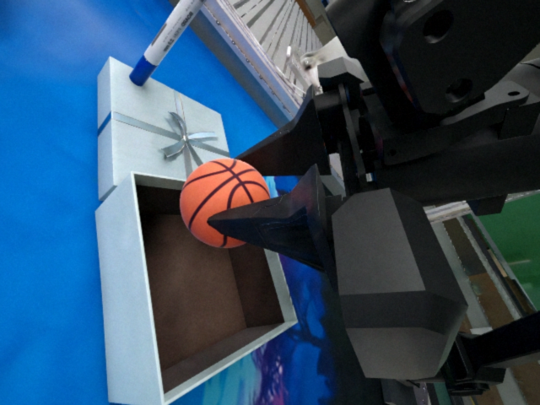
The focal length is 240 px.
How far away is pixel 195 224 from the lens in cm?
14.6

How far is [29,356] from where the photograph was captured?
0.15 meters

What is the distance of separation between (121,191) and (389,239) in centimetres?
18.1

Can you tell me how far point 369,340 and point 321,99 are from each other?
14.3cm

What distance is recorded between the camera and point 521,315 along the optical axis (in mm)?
937

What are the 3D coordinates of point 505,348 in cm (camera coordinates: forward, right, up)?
(33.7, 32.5, -20.1)

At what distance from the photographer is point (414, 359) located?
0.07 metres

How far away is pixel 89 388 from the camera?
0.16m

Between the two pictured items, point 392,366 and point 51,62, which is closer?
point 392,366

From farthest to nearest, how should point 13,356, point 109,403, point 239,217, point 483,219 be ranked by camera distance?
point 483,219, point 109,403, point 13,356, point 239,217

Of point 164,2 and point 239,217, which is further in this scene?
point 164,2

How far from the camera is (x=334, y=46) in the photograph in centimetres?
66.0

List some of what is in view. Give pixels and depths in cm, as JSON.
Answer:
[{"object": "small orange basketball", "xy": [202, 189], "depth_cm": 14.1}]

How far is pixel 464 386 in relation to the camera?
0.40 meters

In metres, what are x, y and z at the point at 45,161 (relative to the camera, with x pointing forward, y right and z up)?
(0.197, -0.181, 0.033)

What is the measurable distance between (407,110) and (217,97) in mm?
410

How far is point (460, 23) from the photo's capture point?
56 millimetres

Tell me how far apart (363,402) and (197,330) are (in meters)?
0.35
